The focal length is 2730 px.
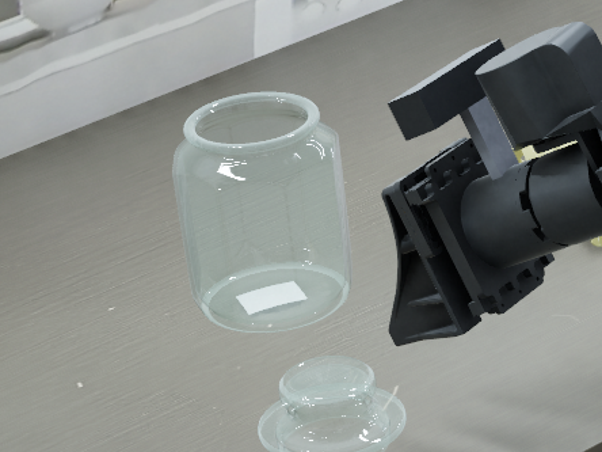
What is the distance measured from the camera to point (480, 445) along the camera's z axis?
1.72 m

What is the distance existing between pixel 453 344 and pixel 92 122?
53.0 cm

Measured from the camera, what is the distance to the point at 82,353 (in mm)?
1902

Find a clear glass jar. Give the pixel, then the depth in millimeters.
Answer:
(279,186), 1839 millimeters

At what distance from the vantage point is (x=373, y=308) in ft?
6.27

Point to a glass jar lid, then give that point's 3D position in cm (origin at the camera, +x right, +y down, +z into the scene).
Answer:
(339, 410), at (2.4, 11.5, 170.2)

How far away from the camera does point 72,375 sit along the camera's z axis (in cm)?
187.5

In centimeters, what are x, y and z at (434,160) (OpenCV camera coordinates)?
(8.1, -4.0, 165.9)

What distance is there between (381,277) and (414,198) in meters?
0.33

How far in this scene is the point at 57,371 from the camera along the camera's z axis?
1882mm

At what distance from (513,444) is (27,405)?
1.121 ft

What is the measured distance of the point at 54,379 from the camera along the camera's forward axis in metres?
1.87

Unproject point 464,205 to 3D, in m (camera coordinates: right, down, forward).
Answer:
(0.098, -0.012, 1.637)

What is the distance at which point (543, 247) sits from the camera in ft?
5.29

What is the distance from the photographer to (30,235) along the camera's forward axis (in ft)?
6.85
